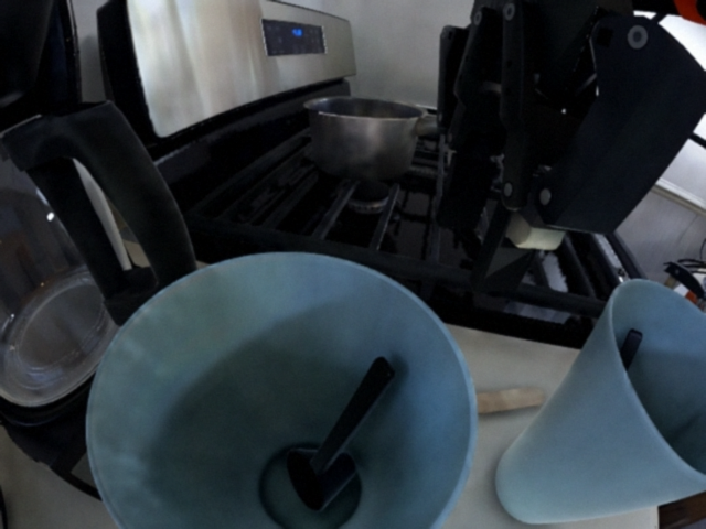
Determine whether the steel saucepan seen at column 393, row 132 is positioned farther from the camera than the gas stove seen at column 523, row 294. Answer: Yep
camera distance: the spot at column 429, row 84 less than the wooden fork seen at column 510, row 403? Answer: Nope
Estimate how far the black measuring spoon seen at column 626, row 351 lies from the gas stove seen at column 523, row 294 in the physical scene. Measure in meters. Answer: 0.124 m
